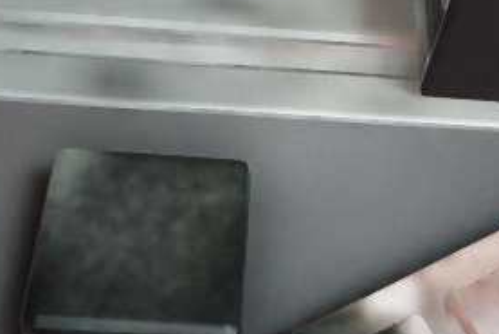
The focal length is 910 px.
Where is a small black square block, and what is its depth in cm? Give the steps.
Pixel: (157, 268)
Opposite edges: (36, 246), (246, 258)
Size in pixels = sqrt((246 - 36)^2 + (258 - 246)^2) = 210 px
Actual size ≈ 3.1 cm
Distance from the camera = focal length * actual size / size in pixels = 910 * 3.1 / 210 = 13.4 cm
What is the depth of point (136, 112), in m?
0.162
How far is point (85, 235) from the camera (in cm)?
13.7
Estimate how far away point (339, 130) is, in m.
0.165
